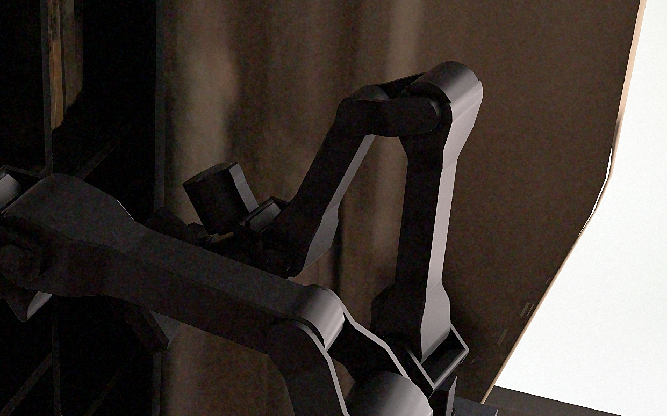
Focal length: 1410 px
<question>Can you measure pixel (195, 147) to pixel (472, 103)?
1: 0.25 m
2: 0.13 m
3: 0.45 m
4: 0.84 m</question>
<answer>3</answer>
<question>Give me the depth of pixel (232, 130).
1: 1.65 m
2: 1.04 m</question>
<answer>1</answer>
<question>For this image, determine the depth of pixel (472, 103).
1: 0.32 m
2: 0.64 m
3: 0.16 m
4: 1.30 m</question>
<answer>4</answer>
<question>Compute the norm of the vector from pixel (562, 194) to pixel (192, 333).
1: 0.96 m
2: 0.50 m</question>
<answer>2</answer>
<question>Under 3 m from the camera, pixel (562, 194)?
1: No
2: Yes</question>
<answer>2</answer>
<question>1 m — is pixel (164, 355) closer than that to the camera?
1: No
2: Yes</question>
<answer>1</answer>
